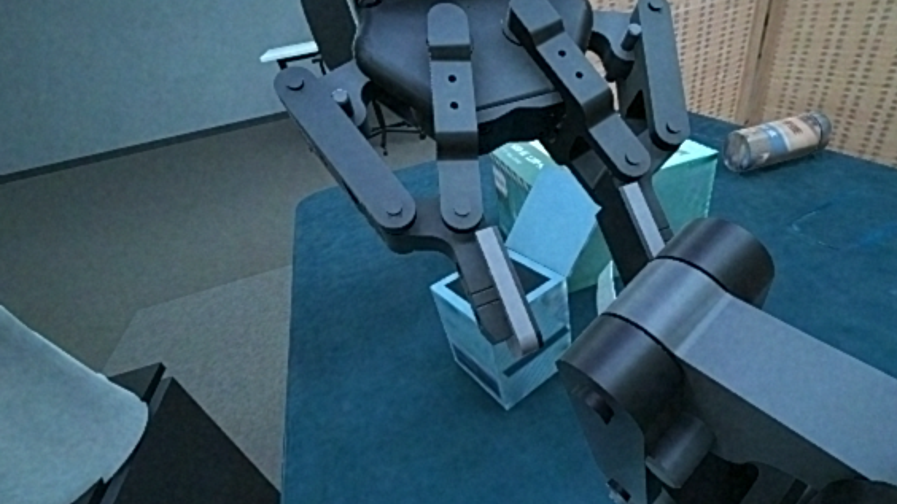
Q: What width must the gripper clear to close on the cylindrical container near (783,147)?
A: 4.8cm.
